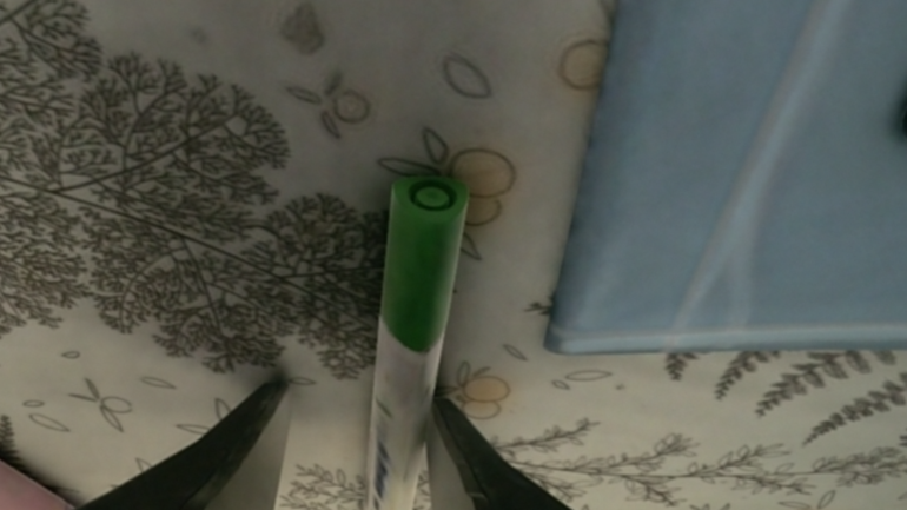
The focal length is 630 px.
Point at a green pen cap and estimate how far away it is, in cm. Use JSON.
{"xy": [436, 224], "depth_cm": 9.3}
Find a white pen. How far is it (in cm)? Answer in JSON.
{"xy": [394, 482], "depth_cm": 14.0}
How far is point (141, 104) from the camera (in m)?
0.097
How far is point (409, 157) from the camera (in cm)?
10.1
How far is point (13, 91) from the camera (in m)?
0.097
